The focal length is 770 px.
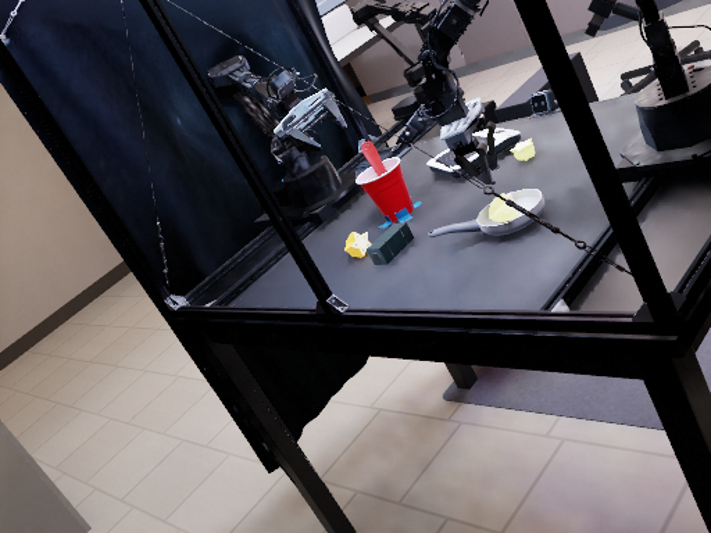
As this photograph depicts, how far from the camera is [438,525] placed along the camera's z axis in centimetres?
190.1

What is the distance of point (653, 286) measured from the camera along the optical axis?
2.729 ft

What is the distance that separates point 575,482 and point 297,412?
2.399 ft

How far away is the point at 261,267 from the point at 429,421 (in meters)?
0.851

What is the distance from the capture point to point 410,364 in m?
2.628

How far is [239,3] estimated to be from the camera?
1928mm

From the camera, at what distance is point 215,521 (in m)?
2.386

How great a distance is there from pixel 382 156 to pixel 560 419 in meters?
0.844

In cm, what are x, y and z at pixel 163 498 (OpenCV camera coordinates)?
(-66.4, 80.4, 265.8)

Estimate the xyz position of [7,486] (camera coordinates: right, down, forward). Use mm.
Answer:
(-1110, 702, 2454)

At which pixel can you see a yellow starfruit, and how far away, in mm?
[360,240], 1509 mm

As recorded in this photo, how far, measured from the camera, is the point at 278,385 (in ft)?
6.665

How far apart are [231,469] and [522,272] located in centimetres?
174.4

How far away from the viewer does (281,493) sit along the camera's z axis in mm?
2344

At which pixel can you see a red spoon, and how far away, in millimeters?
(372, 157), 1620 millimeters

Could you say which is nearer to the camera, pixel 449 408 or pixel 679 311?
pixel 679 311

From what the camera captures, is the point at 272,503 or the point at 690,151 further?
the point at 272,503

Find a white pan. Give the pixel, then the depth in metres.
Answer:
[489,229], 1.274 metres

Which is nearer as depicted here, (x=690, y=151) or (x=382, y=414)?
(x=690, y=151)

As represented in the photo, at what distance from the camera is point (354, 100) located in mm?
2219
